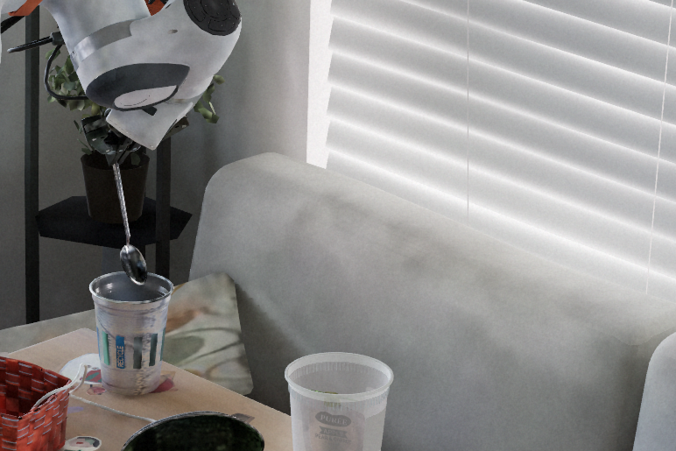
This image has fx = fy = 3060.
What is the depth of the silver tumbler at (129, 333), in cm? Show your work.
Actual size ≈ 7.9 cm
Endpoints: (97, 333), (165, 333)
Size in pixels = 165 - 97 = 68 px
Depth = focal length · actual size / size in pixels = 3060 · 7.9 / 68 = 355.5 cm
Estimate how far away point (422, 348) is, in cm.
450.8
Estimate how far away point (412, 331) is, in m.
4.521
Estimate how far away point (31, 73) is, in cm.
491.6
